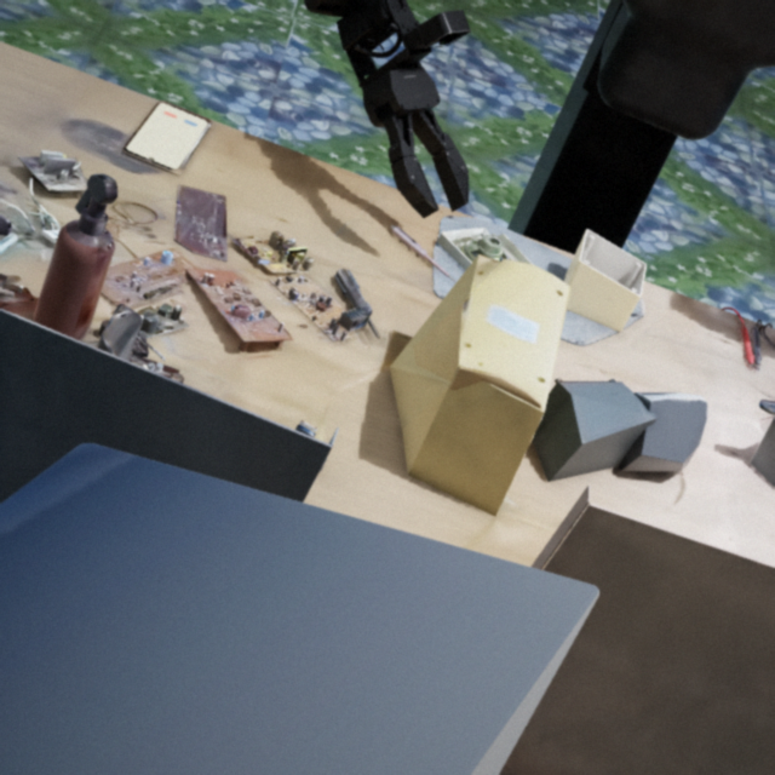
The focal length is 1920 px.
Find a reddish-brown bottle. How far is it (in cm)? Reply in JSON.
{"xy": [74, 296], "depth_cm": 203.1}
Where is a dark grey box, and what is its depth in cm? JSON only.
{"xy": [591, 420], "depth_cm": 215.8}
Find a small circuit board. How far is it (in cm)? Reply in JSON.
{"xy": [275, 253], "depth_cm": 235.3}
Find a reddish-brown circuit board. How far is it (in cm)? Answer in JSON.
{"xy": [230, 297], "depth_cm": 222.7}
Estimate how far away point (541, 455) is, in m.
2.20
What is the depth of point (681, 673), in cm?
164.7
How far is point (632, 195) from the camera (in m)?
2.87
